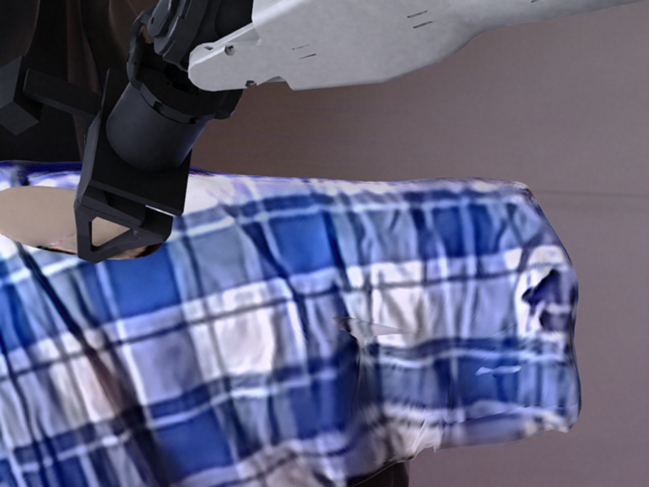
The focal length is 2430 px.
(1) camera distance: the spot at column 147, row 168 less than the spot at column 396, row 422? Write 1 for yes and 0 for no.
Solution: 1
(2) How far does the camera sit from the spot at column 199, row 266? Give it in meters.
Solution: 1.74
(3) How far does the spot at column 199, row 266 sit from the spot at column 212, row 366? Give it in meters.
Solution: 0.08
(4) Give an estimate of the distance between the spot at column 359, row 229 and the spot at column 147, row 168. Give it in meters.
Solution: 0.23
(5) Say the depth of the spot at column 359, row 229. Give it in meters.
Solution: 1.77
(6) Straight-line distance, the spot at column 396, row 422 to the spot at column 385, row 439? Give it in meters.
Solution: 0.02
